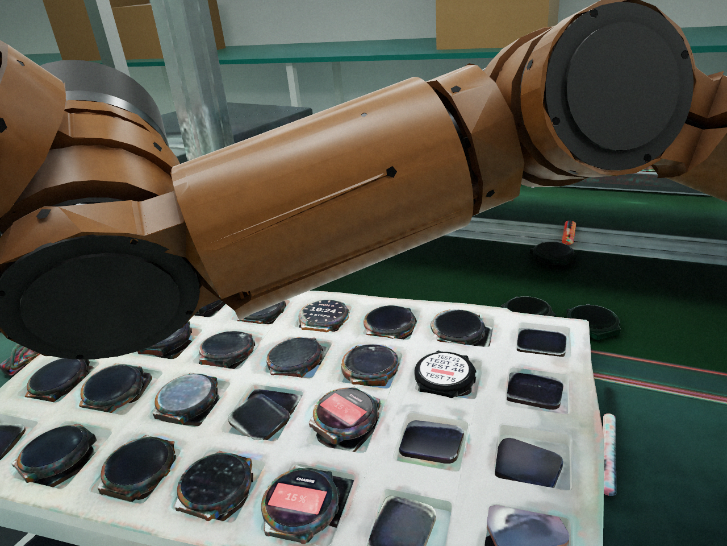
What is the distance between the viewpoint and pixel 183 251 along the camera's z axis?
26.5 cm

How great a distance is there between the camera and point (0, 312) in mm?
251

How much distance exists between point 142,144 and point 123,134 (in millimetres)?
10

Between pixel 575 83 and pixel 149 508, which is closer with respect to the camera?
pixel 575 83

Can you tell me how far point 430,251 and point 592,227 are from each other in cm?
26.4

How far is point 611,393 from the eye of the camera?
1.667 ft

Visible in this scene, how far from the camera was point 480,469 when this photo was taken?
15.58 inches

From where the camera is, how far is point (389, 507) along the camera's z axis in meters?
0.38

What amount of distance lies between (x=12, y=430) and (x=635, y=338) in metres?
0.63

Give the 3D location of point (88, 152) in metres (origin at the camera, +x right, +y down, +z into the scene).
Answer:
(-0.139, -0.061, 0.274)

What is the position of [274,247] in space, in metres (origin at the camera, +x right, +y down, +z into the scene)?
(-0.041, -0.012, 0.250)

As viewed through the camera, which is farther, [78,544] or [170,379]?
[170,379]

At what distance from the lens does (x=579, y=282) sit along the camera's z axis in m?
0.70

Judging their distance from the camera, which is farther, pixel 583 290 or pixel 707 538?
pixel 583 290

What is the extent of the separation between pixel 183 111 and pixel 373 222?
0.41 metres

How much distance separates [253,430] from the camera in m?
0.45

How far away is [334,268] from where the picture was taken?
0.884 ft
